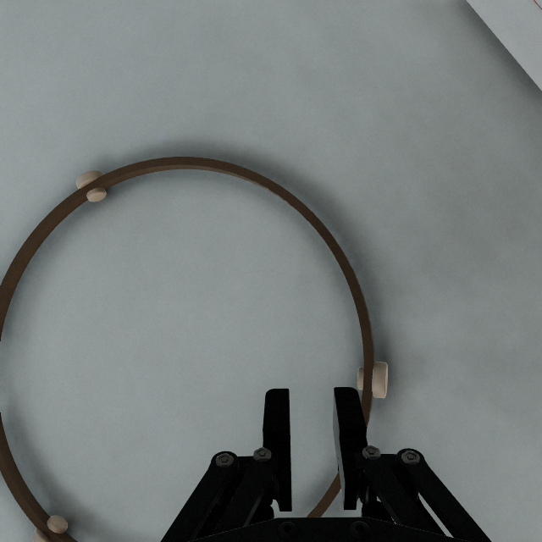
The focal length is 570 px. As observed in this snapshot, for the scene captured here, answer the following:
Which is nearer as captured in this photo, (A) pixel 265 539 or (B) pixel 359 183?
(A) pixel 265 539

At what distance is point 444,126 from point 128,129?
14.7 cm

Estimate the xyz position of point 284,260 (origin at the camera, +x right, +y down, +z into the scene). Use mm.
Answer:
(6, -5, 248)

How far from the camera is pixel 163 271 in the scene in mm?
262

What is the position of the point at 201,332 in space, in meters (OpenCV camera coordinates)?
(-0.030, 0.027, 0.253)

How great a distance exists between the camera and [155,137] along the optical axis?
27.4 centimetres

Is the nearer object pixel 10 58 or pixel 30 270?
pixel 30 270

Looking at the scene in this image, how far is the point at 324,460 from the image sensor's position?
0.23m

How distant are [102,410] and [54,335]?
0.04m

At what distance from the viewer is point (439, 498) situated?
0.14 meters

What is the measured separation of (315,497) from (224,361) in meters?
0.07

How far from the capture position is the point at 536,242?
0.22 m

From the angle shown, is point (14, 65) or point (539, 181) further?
point (14, 65)

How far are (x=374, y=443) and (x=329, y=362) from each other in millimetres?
36

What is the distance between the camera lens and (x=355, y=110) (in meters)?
0.25

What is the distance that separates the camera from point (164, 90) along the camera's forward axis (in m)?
0.28

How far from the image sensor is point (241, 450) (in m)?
0.24

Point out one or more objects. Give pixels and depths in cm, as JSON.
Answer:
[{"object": "roller ring", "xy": [91, 189], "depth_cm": 26.6}]
